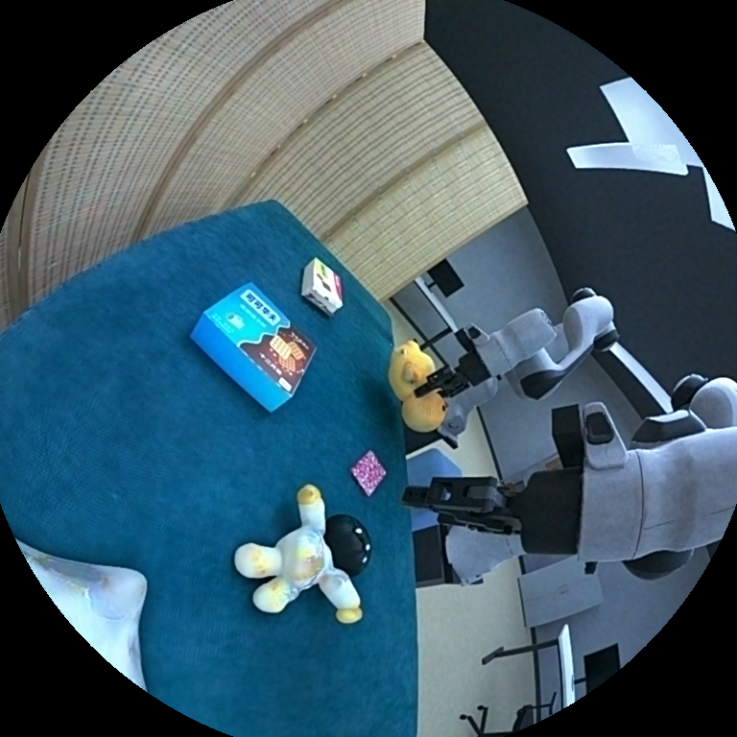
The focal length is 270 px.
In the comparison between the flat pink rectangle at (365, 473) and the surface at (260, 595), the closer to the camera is the surface at (260, 595).
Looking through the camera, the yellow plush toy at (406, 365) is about 22.9 inches away.
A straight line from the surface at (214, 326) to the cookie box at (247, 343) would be 2.0 inches long.
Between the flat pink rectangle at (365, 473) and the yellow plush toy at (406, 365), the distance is 9.7 inches.
